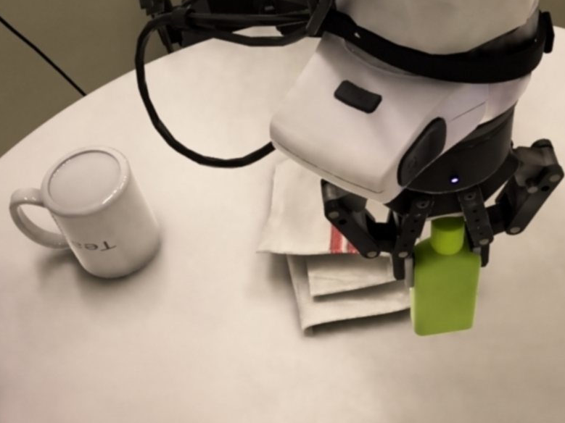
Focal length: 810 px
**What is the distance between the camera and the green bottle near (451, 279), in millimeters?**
509 millimeters

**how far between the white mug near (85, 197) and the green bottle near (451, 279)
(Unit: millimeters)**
335 millimeters

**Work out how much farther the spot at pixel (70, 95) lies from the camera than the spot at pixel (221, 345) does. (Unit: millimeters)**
1390 millimeters

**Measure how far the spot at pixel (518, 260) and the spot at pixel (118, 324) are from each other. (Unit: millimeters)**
354 millimeters

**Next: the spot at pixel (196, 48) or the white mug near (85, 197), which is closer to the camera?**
the white mug near (85, 197)

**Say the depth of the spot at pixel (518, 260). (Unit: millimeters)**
694 millimeters

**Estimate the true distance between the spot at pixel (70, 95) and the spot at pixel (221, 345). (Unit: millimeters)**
1531 millimeters

